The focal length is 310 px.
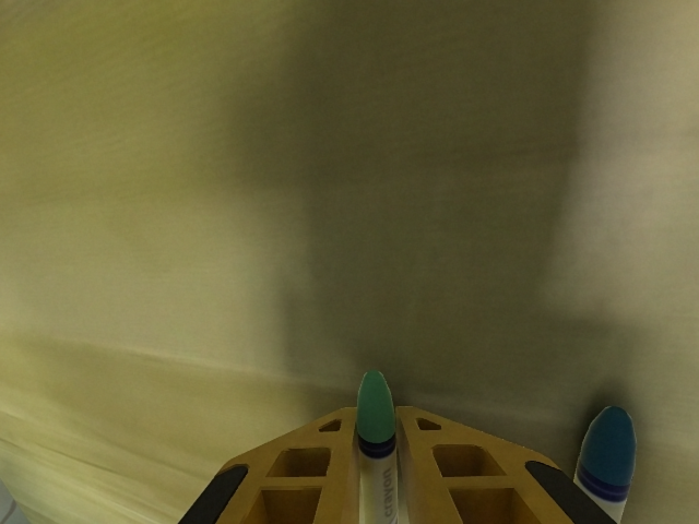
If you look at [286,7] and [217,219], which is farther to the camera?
[217,219]

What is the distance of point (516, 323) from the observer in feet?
0.255

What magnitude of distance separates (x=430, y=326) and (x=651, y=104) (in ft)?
0.208

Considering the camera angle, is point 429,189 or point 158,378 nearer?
point 429,189

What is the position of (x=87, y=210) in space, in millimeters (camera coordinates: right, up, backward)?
(-100, 20, -120)

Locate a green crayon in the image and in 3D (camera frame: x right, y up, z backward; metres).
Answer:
[379, 452], at (0.008, -0.048, -0.079)

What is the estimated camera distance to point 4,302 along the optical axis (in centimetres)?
17.2

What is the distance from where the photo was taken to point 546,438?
0.086m

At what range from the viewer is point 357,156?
0.077 meters

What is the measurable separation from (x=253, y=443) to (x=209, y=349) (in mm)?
48

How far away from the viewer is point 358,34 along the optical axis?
0.068m

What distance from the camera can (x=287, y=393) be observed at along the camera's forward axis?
4.59 inches

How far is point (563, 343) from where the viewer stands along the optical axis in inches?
2.97

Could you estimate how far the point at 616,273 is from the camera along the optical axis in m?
0.067

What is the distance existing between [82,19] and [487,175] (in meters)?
0.122

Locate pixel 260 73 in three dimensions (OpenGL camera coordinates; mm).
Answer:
(-22, 47, -78)

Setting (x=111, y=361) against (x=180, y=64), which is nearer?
(x=180, y=64)

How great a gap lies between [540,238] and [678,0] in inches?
1.69
